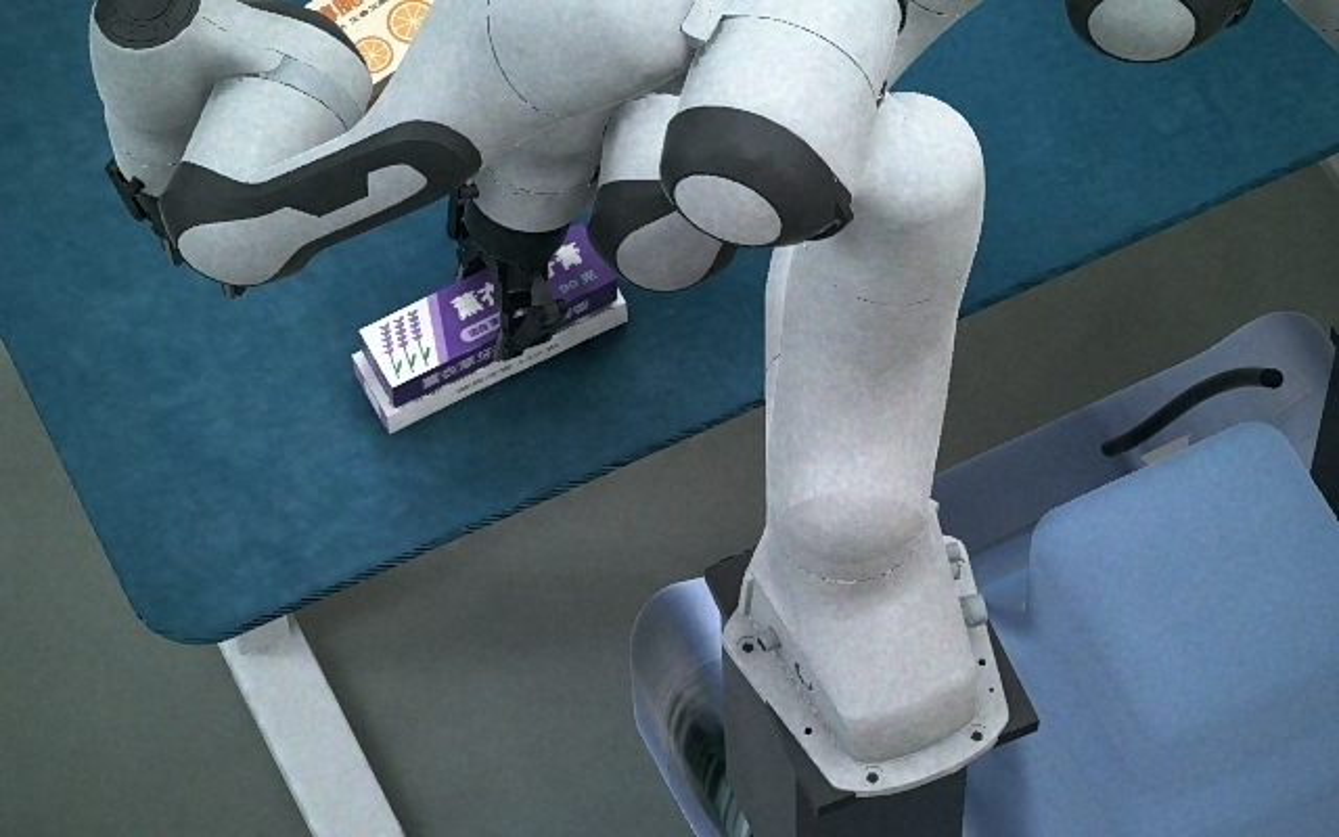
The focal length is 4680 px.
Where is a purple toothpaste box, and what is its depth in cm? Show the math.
Location: (455, 325)
Edge pixels: (420, 300), (458, 378)
Apparent span = sqrt((458 - 420)^2 + (378 - 300)^2) = 87 px
Real span ≈ 6.3 cm
Depth = focal length * real span / apparent span = 4680 * 6.3 / 87 = 338.9 cm
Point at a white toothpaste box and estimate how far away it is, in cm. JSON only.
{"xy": [423, 409], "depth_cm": 341.9}
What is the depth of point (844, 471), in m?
2.957
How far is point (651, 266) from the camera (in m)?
3.139
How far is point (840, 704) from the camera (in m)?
3.234
